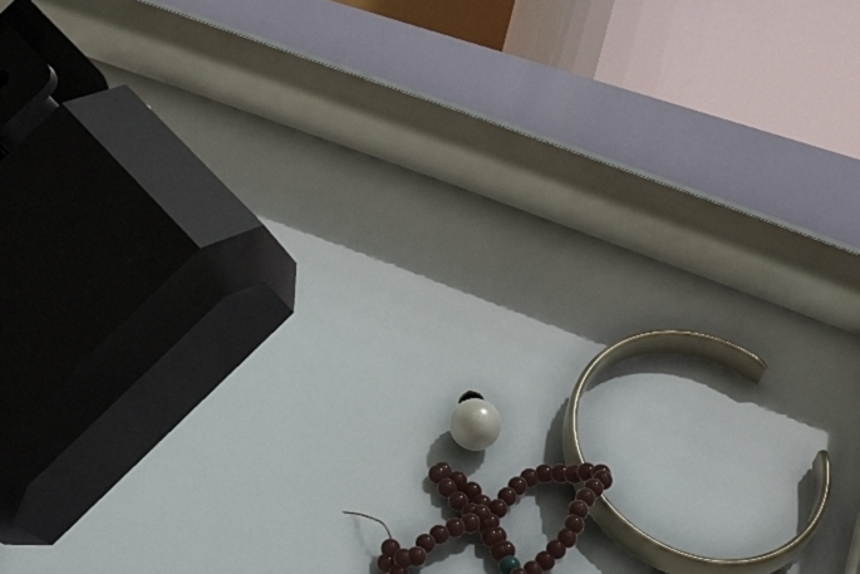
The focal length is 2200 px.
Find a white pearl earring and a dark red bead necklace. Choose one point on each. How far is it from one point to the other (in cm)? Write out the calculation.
White pearl earring: pixel (476, 431), depth ≈ 54.6 cm
Dark red bead necklace: pixel (447, 481), depth ≈ 54.4 cm
Difference across the image ≈ 1.4 cm
Depth difference = 54.6 − 54.4 = 0.2 cm
Total distance = √(difference across the image² + depth difference²) = √(1.4² + 0.2²) = 1.4 cm
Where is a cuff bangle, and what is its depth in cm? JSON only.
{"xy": [676, 564], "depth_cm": 53.1}
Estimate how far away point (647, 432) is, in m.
0.562
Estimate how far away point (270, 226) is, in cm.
59.7
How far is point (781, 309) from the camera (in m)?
0.589
